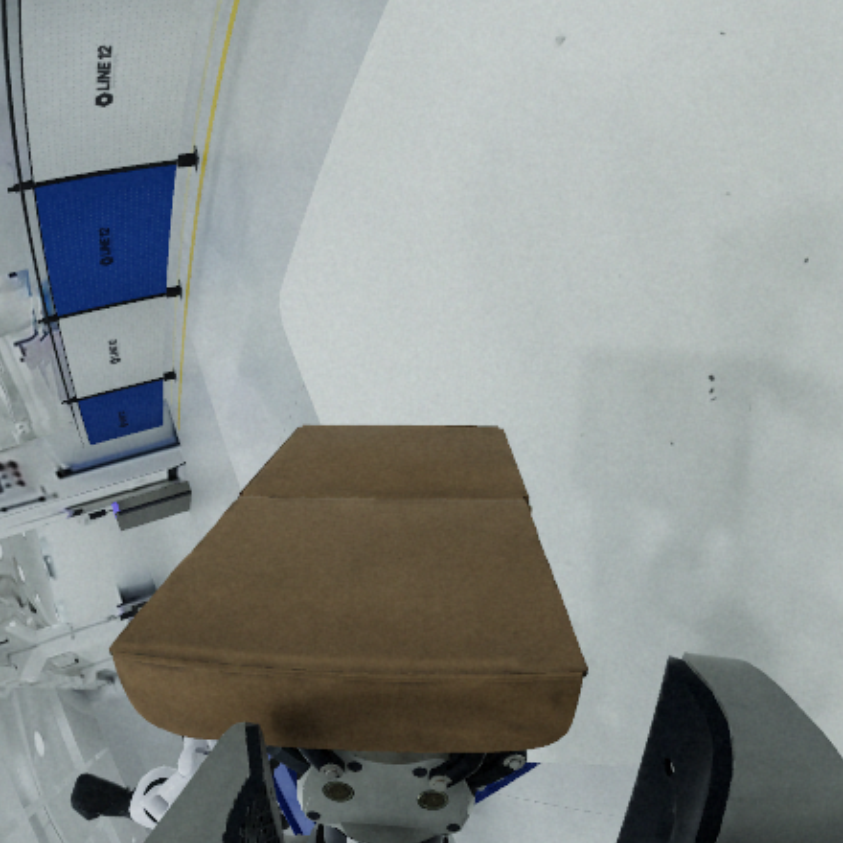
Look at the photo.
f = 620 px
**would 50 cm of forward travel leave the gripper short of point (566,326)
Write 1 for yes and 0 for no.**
0

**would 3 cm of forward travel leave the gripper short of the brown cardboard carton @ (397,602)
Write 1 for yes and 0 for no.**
0

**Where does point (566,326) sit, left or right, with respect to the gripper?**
right

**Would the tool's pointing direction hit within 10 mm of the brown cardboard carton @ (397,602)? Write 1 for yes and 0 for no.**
0

